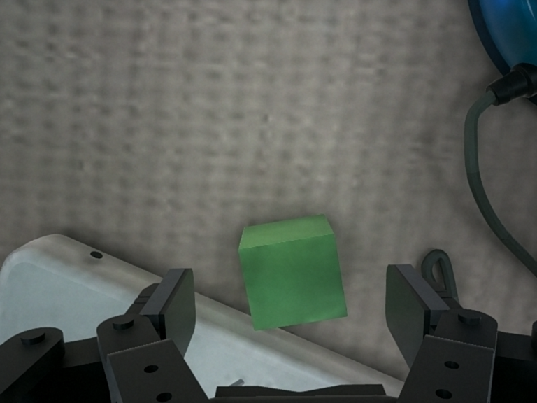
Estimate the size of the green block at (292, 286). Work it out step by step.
Real size: about 4.4 cm
Opposite edges: (282, 221), (299, 323)
Apparent size = sqrt((299 - 282)^2 + (323 - 221)^2) = 103 px
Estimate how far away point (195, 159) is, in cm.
19.4
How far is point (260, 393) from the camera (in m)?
0.082
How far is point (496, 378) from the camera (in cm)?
9.9
